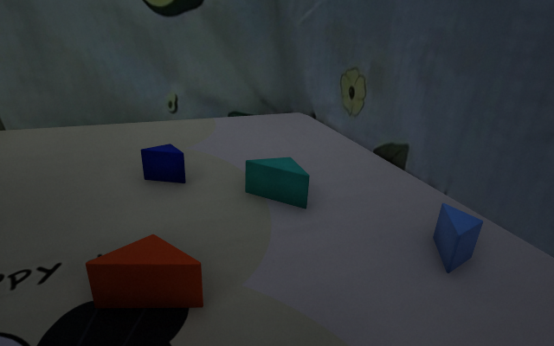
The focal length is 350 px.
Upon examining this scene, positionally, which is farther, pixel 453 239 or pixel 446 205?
pixel 446 205

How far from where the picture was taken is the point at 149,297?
0.174 meters

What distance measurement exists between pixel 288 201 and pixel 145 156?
12.7 centimetres

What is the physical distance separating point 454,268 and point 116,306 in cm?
19.2

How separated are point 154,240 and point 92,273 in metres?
0.031

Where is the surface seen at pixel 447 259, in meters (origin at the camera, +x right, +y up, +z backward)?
(0.103, -0.053, -0.214)

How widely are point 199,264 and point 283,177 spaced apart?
0.120 metres

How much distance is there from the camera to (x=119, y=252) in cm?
17.3

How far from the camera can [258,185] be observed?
0.287m

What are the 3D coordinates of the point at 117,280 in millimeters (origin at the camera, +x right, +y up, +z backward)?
(-76, -52, -169)

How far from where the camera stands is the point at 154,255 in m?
0.172

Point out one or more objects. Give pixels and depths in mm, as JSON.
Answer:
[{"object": "teal triangular block", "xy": [284, 173], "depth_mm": 272}, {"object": "light blue triangular block", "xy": [467, 227], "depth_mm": 208}, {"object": "orange triangular block", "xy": [122, 275], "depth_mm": 168}, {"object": "dark blue triangular block", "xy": [155, 164], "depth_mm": 301}]

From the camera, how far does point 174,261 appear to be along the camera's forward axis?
6.63 inches

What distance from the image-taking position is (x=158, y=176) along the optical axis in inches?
12.04

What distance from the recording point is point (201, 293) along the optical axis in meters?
0.175

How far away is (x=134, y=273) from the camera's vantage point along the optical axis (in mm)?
168

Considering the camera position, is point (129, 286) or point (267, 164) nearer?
point (129, 286)

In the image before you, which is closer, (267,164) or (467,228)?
(467,228)
